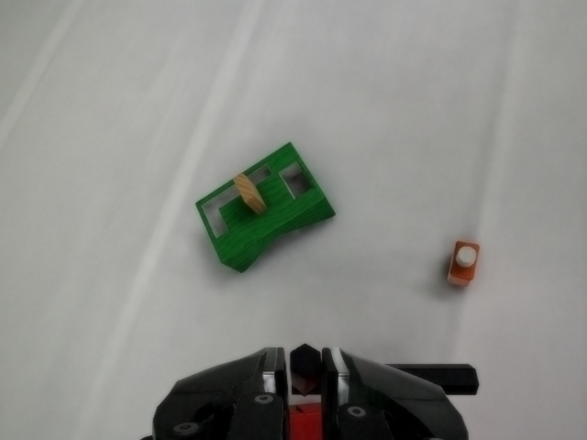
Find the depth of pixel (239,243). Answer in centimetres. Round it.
Approx. 27 centimetres
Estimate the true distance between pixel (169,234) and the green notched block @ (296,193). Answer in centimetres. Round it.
Approx. 13 centimetres
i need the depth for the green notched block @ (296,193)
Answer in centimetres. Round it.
Approx. 29 centimetres
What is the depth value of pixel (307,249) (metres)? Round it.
Approx. 0.30 metres
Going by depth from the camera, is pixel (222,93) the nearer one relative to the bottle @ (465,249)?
No
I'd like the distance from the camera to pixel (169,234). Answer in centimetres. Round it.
Approx. 34 centimetres
